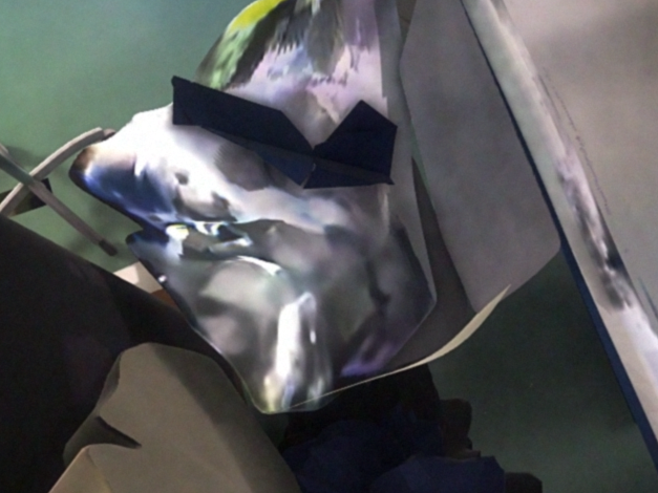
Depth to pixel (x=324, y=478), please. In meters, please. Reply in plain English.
The depth of pixel (x=324, y=478) is 0.732m.
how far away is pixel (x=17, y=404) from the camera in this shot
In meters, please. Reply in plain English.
Relative to the camera, pixel (x=17, y=404) sits at a depth of 0.308m.
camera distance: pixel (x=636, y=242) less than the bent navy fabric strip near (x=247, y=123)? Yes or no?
yes
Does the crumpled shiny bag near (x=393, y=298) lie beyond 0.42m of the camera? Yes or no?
yes
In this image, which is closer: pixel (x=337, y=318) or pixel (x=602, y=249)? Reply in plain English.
Between pixel (x=337, y=318) and pixel (x=602, y=249), the one more in the foreground is pixel (x=602, y=249).
